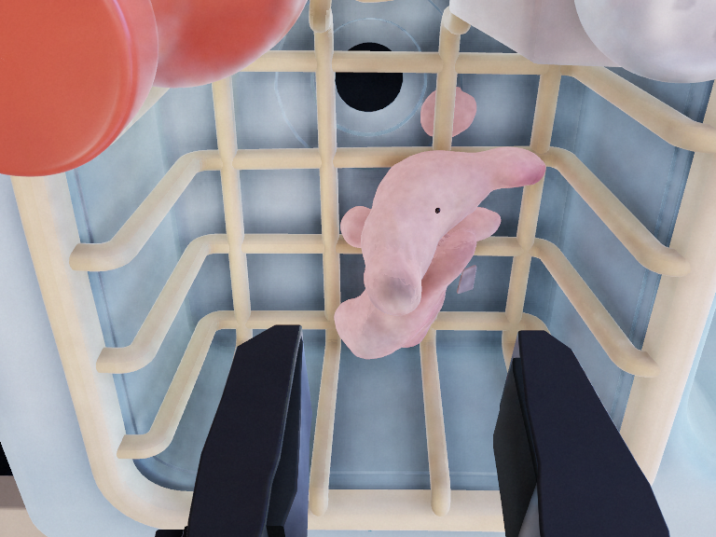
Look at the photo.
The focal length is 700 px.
**Work out how far the pink toy @ 406,275 is from the camera's viewpoint.
A. 15 centimeters B. 60 centimeters C. 30 centimeters**
A

**From the camera, how far is the yellow dish rack @ 121,475?
A. 16 centimeters B. 23 centimeters C. 11 centimeters**
A

**Camera distance of the spot at 473,85?
A. 11 centimeters B. 18 centimeters**
B

